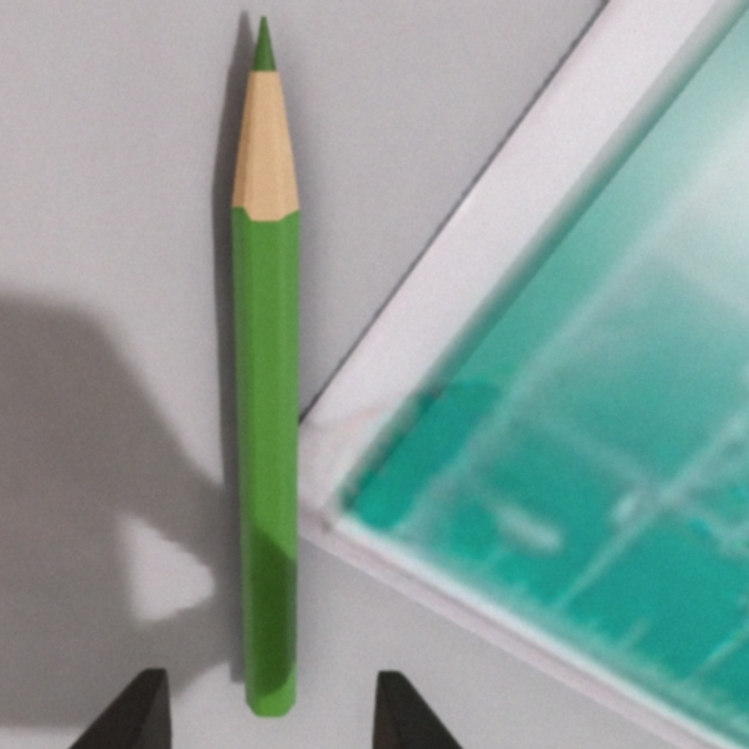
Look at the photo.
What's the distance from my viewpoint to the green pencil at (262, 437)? ~10.6 centimeters
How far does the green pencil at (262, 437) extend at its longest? ~9.3 centimeters
